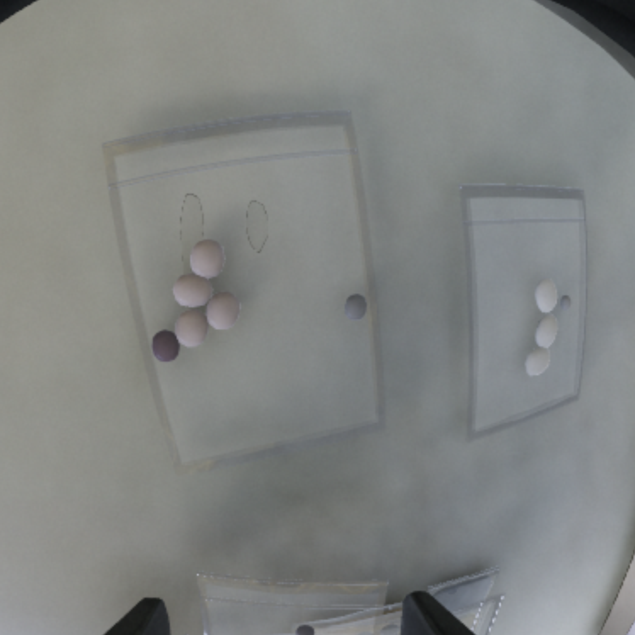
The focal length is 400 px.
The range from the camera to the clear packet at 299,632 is 3.0 in.
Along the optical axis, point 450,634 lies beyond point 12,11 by 2.0 in.
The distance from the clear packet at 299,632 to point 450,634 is 1.5 in.
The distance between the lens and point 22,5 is 0.4 in.
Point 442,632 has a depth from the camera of 2.4 in.
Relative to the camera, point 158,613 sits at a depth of 2.7 in.
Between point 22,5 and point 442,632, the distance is 3.8 in.
